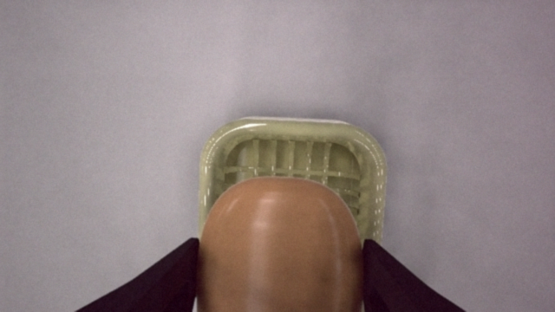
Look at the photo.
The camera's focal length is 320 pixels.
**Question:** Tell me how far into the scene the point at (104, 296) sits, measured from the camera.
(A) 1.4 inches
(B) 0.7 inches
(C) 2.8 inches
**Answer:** (C)

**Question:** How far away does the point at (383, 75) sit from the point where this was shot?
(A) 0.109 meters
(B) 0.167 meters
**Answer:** (B)

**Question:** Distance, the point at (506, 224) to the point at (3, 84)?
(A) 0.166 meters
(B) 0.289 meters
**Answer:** (B)

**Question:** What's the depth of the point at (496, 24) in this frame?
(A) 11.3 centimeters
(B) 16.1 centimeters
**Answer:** (B)

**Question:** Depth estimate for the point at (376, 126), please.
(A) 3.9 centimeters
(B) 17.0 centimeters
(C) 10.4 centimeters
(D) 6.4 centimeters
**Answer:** (B)

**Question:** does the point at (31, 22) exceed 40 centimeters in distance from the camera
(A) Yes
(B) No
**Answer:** (B)

